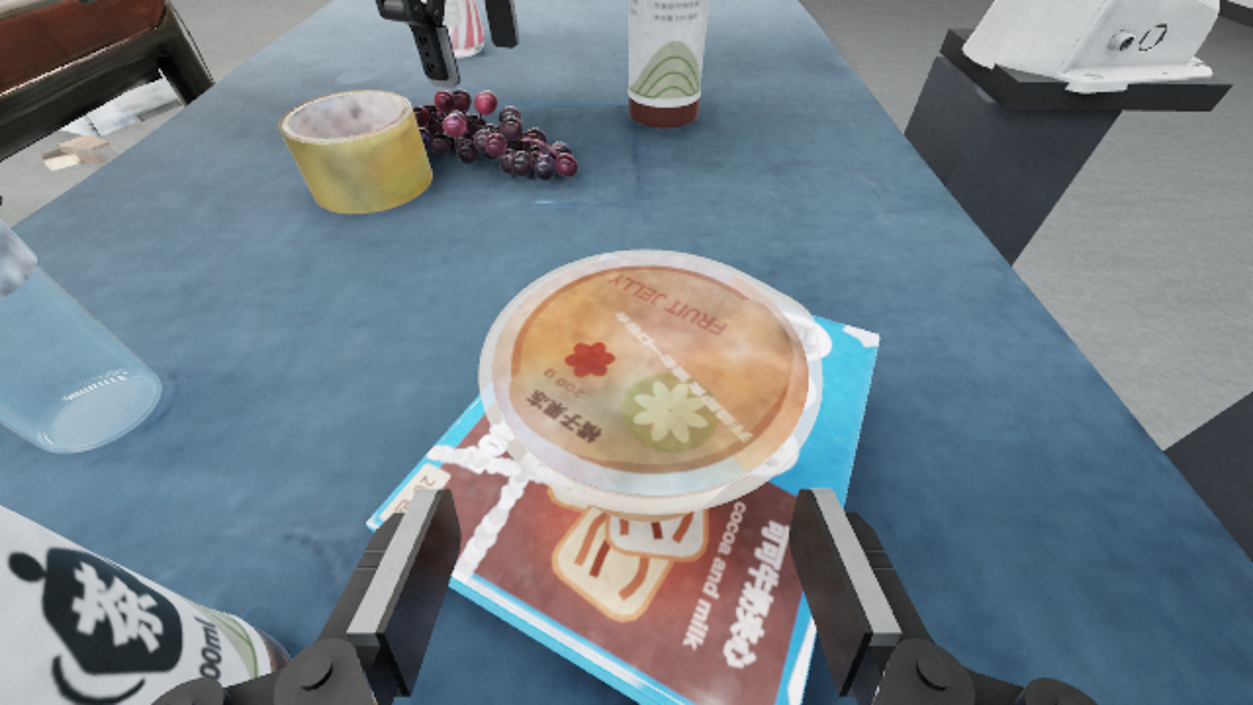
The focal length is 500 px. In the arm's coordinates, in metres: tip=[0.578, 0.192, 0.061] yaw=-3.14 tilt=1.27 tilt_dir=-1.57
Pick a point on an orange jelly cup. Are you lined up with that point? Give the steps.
Orange jelly cup: at (699, 363)
Going straight down, the gripper lands at: (625, 514)
Gap right in the image ≈ 0.020 m
Gap up in the image ≈ 0.027 m
Image right, in the arm's axes = (cos(yaw), sin(yaw)) = (cos(-3.14), sin(-3.14)) = (-1.000, -0.002)
Image up, in the arm's axes = (-sin(yaw), cos(yaw)) = (0.002, -1.000)
Move = gap right · image right + gap up · image up = 0.020 · (-1.000, -0.002) + 0.027 · (0.002, -1.000) = (-0.020, -0.027) m
Goal = tip + move = (0.578, 0.192) + (-0.020, -0.027) = (0.558, 0.165) m
Length of the move = √((-0.020)² + (-0.027)²) = 0.034 m
Lined up (within 0.02 m)? 0.034 ≥ 0.02, so no
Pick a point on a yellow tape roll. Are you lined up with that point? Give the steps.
Yellow tape roll: at (341, 155)
Going straight down, the gripper lands at: (625, 514)
Gap right in the image ≈ -0.193 m
Gap up in the image ≈ 0.265 m
Image right, in the arm's axes = (cos(yaw), sin(yaw)) = (cos(-3.14), sin(-3.14)) = (-1.000, -0.002)
Image up, in the arm's axes = (-sin(yaw), cos(yaw)) = (0.002, -1.000)
Move = gap right · image right + gap up · image up = -0.193 · (-1.000, -0.002) + 0.265 · (0.002, -1.000) = (0.194, -0.265) m
Goal = tip + move = (0.578, 0.192) + (0.194, -0.265) = (0.772, -0.073) m
Length of the move = √(0.194² + (-0.265)²) = 0.328 m
Lined up (within 0.02 m)? 0.328 ≥ 0.02, so no
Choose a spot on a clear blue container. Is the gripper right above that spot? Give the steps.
Clear blue container: at (67, 361)
Going straight down, the gripper lands at: (625, 514)
Gap right in the image ≈ -0.236 m
Gap up in the image ≈ 0.078 m
Image right, in the arm's axes = (cos(yaw), sin(yaw)) = (cos(-3.14), sin(-3.14)) = (-1.000, -0.002)
Image up, in the arm's axes = (-sin(yaw), cos(yaw)) = (0.002, -1.000)
Move = gap right · image right + gap up · image up = -0.236 · (-1.000, -0.002) + 0.078 · (0.002, -1.000) = (0.236, -0.078) m
Goal = tip + move = (0.578, 0.192) + (0.236, -0.078) = (0.814, 0.114) m
Length of the move = √(0.236² + (-0.078)²) = 0.249 m
Lined up (within 0.02 m)? 0.249 ≥ 0.02, so no
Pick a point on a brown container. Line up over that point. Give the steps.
Brown container: at (668, 61)
Going straight down, the gripper lands at: (625, 514)
Gap right in the image ≈ 0.036 m
Gap up in the image ≈ 0.404 m
Image right, in the arm's axes = (cos(yaw), sin(yaw)) = (cos(-3.14), sin(-3.14)) = (-1.000, -0.002)
Image up, in the arm's axes = (-sin(yaw), cos(yaw)) = (0.002, -1.000)
Move = gap right · image right + gap up · image up = 0.036 · (-1.000, -0.002) + 0.404 · (0.002, -1.000) = (-0.035, -0.404) m
Goal = tip + move = (0.578, 0.192) + (-0.035, -0.404) = (0.543, -0.212) m
Length of the move = √((-0.035)² + (-0.404)²) = 0.406 m
Lined up to begin with (within 0.02 m)? 0.406 ≥ 0.02, so no
